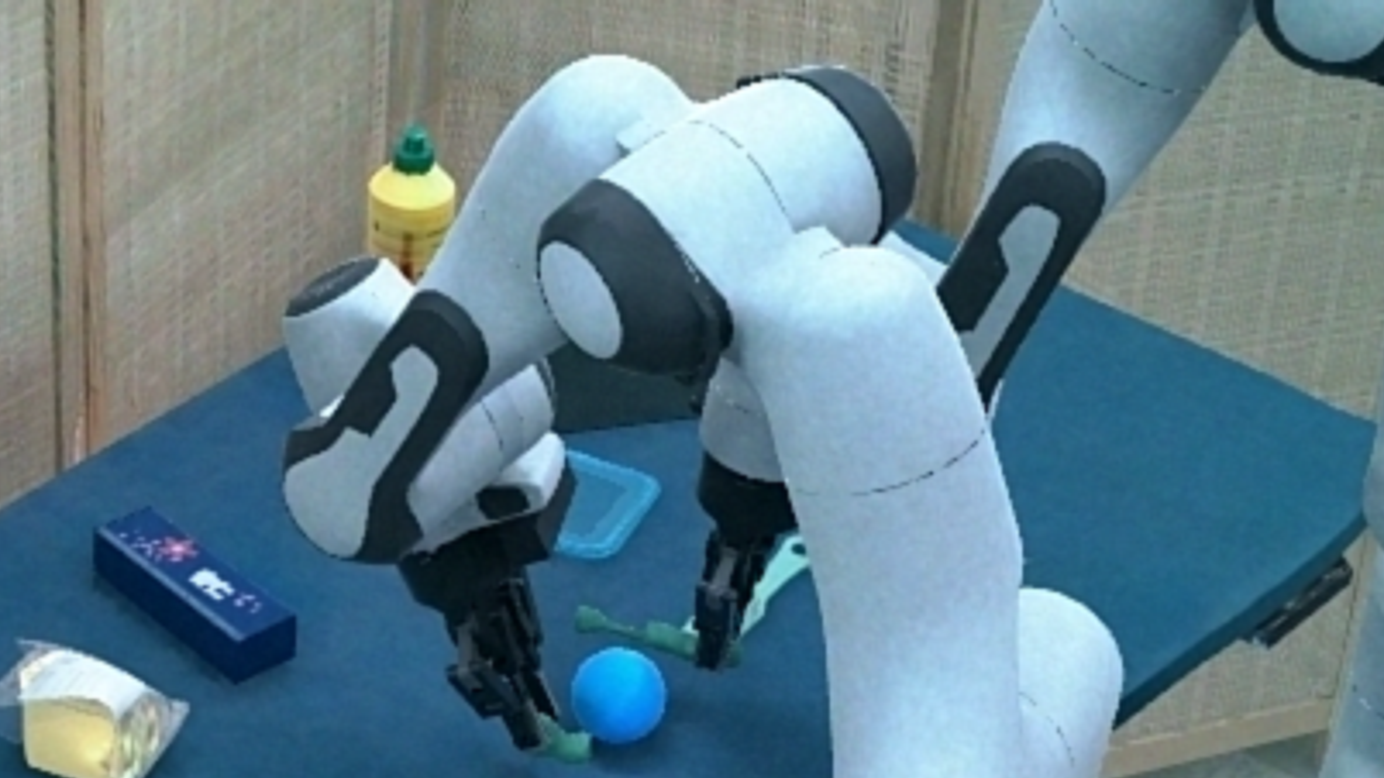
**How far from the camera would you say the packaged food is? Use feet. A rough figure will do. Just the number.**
10

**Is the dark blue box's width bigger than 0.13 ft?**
Yep

